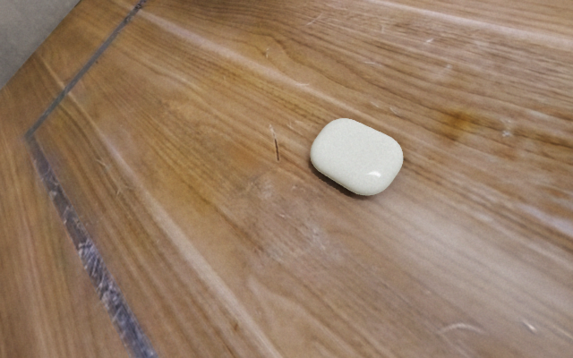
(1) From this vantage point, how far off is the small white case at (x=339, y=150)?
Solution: I'd say 14.2 cm.
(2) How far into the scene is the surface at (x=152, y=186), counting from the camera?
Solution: The depth is 21.6 cm.
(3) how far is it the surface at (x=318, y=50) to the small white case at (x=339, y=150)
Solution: Best guess: 12.1 cm.
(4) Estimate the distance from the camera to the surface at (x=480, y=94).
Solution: I'd estimate 14.6 cm.
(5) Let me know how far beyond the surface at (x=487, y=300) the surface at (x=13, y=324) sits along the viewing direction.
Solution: I'd say 10.5 cm.
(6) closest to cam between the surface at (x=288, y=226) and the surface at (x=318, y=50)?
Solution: The surface at (x=288, y=226) is nearer.
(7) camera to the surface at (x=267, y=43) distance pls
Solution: About 22.7 cm from the camera.
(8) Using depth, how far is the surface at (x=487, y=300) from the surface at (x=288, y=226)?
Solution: roughly 12.1 cm
